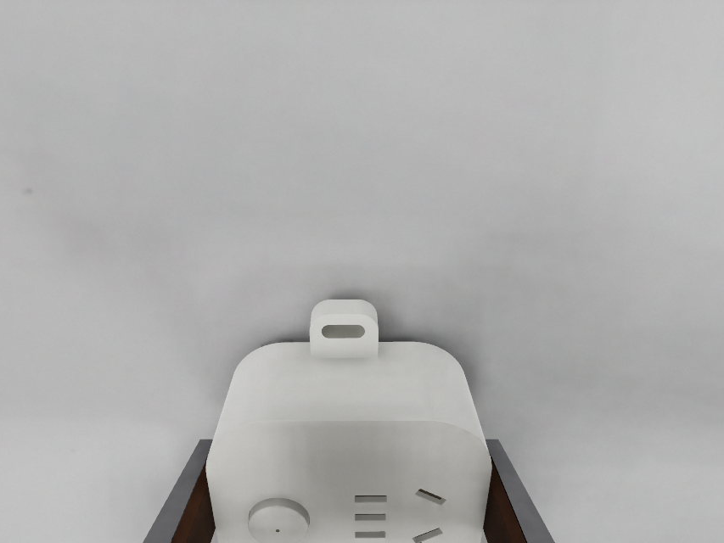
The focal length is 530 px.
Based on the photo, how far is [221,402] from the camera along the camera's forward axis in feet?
0.531

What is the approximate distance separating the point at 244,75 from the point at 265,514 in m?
0.102

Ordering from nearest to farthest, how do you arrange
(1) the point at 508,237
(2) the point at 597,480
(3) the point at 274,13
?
(3) the point at 274,13 → (1) the point at 508,237 → (2) the point at 597,480

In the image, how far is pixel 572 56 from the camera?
0.120 metres

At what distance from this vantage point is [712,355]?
158 millimetres

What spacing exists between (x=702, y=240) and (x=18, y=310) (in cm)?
18.5

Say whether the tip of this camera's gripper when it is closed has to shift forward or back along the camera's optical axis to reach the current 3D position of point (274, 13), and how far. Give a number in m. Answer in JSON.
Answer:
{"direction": "back", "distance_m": 0.030}

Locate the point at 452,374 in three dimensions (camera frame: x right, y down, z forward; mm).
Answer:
(23, 26, 137)

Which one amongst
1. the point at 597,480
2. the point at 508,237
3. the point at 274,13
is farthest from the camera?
the point at 597,480

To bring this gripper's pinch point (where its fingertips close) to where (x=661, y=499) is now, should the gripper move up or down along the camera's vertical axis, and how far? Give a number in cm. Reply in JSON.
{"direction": "down", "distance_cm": 2.5}

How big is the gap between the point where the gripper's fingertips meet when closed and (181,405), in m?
0.056

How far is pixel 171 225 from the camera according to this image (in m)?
0.136

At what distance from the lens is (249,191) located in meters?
0.132

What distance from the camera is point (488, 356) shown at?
156mm

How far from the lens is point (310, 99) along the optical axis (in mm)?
123

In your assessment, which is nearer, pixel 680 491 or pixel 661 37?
pixel 661 37

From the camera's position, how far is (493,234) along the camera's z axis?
0.139 meters

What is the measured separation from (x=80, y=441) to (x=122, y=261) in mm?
68

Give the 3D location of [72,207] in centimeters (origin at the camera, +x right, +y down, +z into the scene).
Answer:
(-7.3, -1.6, 13.3)

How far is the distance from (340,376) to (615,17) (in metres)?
0.102

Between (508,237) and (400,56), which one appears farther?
(508,237)

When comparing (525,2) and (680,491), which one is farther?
(680,491)

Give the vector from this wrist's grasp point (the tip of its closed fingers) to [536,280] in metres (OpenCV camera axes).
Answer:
(0.051, -0.051, 0.001)

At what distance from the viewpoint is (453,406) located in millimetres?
124

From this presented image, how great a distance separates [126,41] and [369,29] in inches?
2.11

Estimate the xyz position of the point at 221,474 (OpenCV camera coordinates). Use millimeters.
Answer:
(-33, 47, 123)

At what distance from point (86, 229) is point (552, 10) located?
4.82 inches
